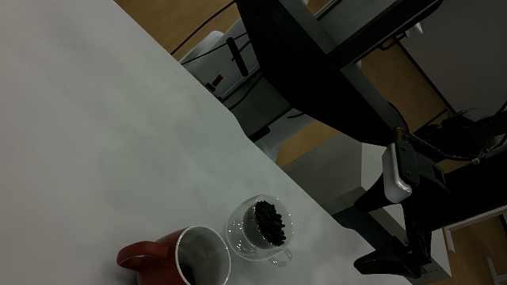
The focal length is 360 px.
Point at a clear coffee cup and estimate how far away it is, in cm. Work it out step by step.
Position in the image: (249, 243)
Opposite edges: (225, 227), (293, 232)
Span in the image = sqrt((293 - 225)^2 + (232 - 227)^2) = 68 px
Real span: about 10.8 cm
Distance from the camera = focal length * real span / span in the image = 360 * 10.8 / 68 = 57.2 cm
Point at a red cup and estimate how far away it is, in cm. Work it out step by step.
Position in the image: (166, 256)
Opposite edges: (117, 254), (229, 254)
Span in the image = 229 - 117 = 112 px
Real span: about 13.3 cm
Distance from the camera = focal length * real span / span in the image = 360 * 13.3 / 112 = 42.8 cm
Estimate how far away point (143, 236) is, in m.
0.49
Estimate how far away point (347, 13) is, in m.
0.93
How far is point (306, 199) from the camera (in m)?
0.80
